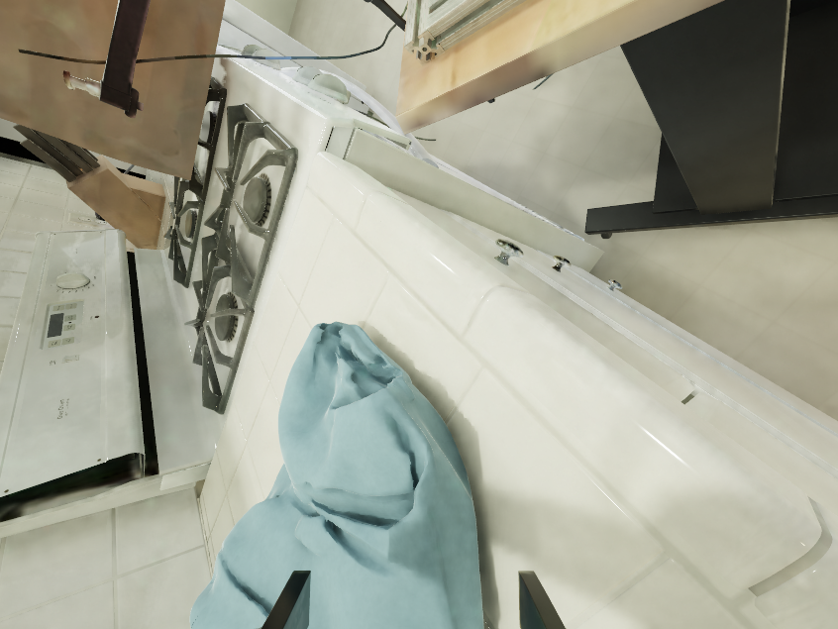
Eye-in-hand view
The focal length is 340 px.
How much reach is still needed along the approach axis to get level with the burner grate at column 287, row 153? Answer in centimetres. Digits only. 22.2
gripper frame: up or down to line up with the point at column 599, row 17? up
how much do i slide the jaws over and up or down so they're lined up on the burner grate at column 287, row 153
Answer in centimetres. left by 15.3, then up by 33.4
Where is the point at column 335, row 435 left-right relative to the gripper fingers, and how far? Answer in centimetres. left by 4.7
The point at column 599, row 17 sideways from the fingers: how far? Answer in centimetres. right by 14.9
